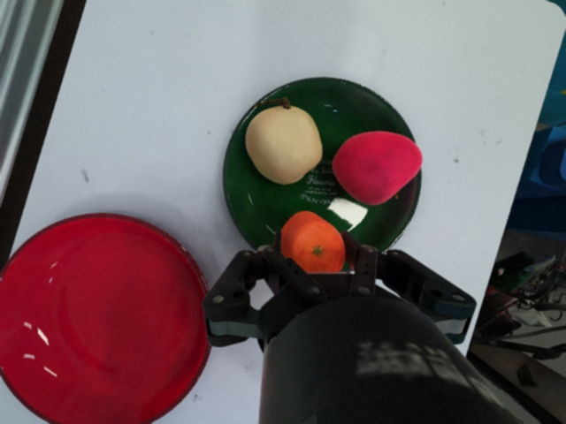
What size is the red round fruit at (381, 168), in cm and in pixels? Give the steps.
True size ≈ 7.1 cm
Edges: (347, 140), (403, 186)
Size in the image = sqrt((403 - 347)^2 + (186 - 140)^2) = 72 px
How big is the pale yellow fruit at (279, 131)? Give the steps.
True size ≈ 8.8 cm
Edges: (269, 99), (296, 181)
Size in the image = sqrt((296 - 269)^2 + (181 - 99)^2) = 86 px
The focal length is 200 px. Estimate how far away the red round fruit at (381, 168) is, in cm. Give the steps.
Depth = focal length * true size / size in the image = 200 * 7.1 / 72 = 19.7 cm
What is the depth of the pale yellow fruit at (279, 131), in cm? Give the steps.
Depth = focal length * true size / size in the image = 200 * 8.8 / 86 = 20.5 cm
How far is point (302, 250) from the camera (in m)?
0.17
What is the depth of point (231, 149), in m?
0.23
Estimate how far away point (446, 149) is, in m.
0.27
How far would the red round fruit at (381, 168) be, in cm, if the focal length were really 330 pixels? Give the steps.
Depth = focal length * true size / size in the image = 330 * 7.1 / 72 = 32.5 cm
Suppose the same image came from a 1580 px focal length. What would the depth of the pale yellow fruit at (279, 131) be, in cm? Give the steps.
Depth = focal length * true size / size in the image = 1580 * 8.8 / 86 = 161.7 cm
